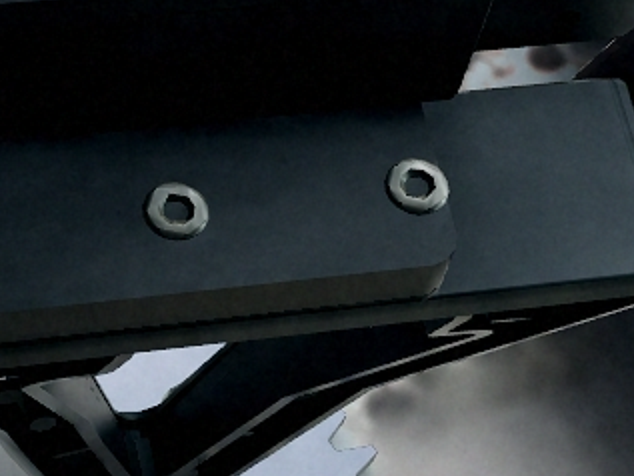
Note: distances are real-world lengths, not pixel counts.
dist the spot at (603, 103) to the spot at (289, 13)?
Answer:
4.0 cm
dist the spot at (13, 63) to the spot at (275, 441)?
Answer:
8.2 cm
dist the spot at (391, 427) to the spot at (137, 137)?
Answer:
18.5 cm
Report the depth value at the spot at (275, 441).
Answer:
34.5 cm
Tell me if the spot at (391, 427) is farther away than the spot at (137, 137). (Y/N)
Answer:
Y
Along the viewing direction, how far away is the spot at (289, 13)?
Answer:
27.4 cm
What's the distance from my viewpoint to the spot at (249, 235)?
Answer:
28.2 cm
Looking at this photo, what's the depth of the spot at (13, 63)?
Answer:
27.2 cm
